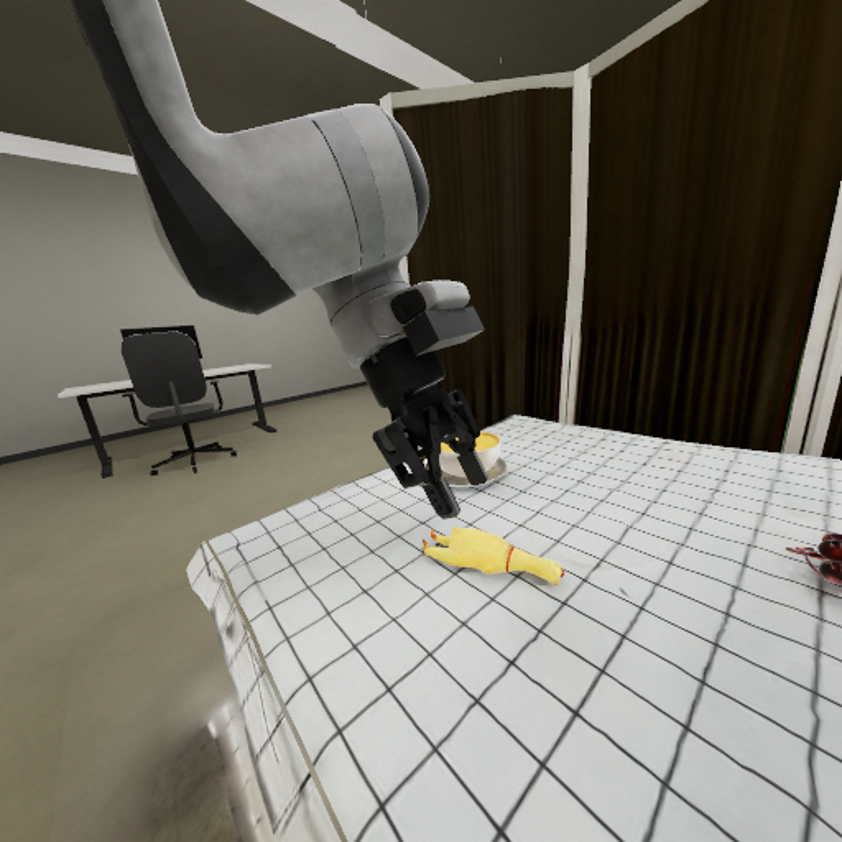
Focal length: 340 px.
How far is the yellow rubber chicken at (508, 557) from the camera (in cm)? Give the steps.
Real span ≈ 13.7 cm
Endpoints: (434, 540), (563, 570)
Span in the image = sqrt((563 - 434)^2 + (570 - 540)^2) = 132 px
Distance from the camera = focal length * real span / span in the image = 340 * 13.7 / 132 = 35.3 cm
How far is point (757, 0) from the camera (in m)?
0.559
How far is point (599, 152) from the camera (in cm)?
79.0
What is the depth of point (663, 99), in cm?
67.9
